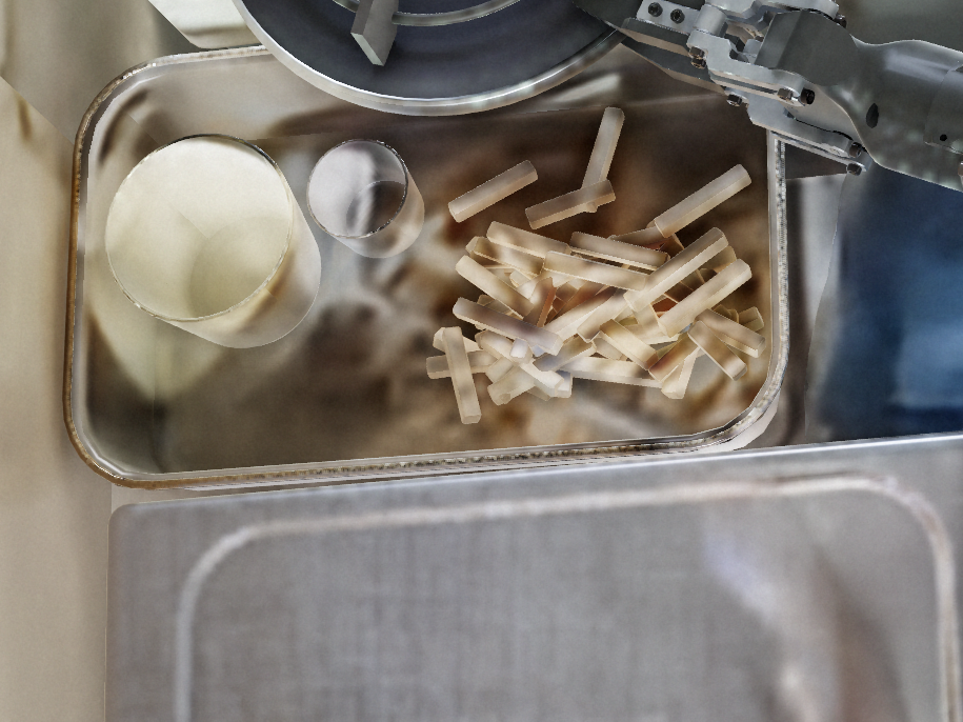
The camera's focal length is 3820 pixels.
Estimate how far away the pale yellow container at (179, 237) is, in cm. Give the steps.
Real span ≈ 9.1 cm
Edge pixels: (116, 192), (319, 281)
Span in the image = sqrt((319 - 116)^2 + (281 - 192)^2) = 222 px
Depth = focal length * real span / span in the image = 3820 * 9.1 / 222 = 156.6 cm
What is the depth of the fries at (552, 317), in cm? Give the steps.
Real span ≈ 13.6 cm
Edge pixels: (433, 345), (751, 271)
Span in the image = sqrt((751 - 433)^2 + (345 - 271)^2) = 326 px
Depth = focal length * real span / span in the image = 3820 * 13.6 / 326 = 159.4 cm
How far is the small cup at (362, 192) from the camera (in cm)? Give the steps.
Real span ≈ 5.2 cm
Edge pixels: (317, 162), (420, 231)
Span in the image = sqrt((420 - 317)^2 + (231 - 162)^2) = 124 px
Depth = focal length * real span / span in the image = 3820 * 5.2 / 124 = 160.2 cm
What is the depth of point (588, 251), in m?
1.522
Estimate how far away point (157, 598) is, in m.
1.439
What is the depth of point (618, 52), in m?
1.543
